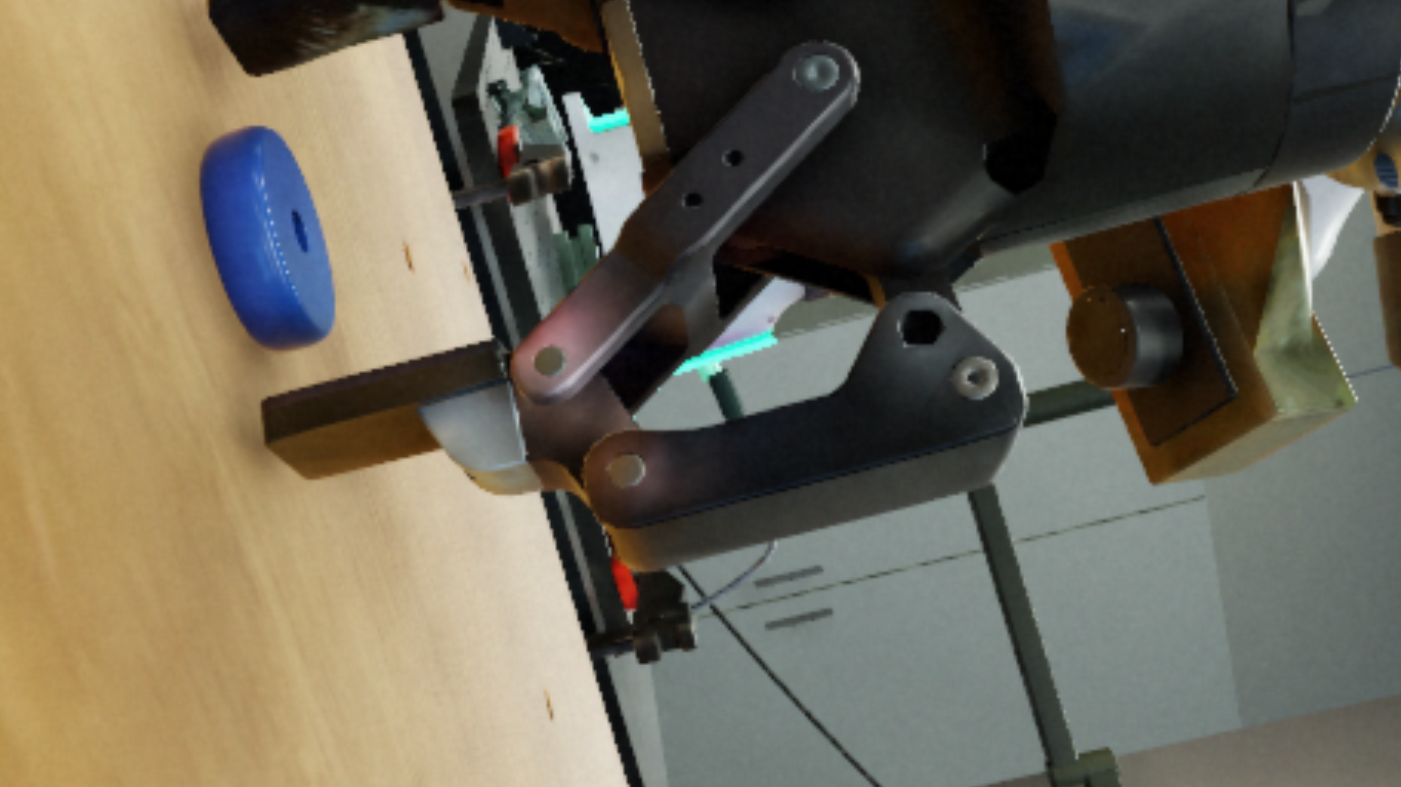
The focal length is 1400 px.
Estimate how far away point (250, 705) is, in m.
0.188
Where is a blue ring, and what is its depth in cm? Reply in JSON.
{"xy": [268, 272], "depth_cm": 22.1}
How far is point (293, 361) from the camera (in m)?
0.257
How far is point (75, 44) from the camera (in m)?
0.188
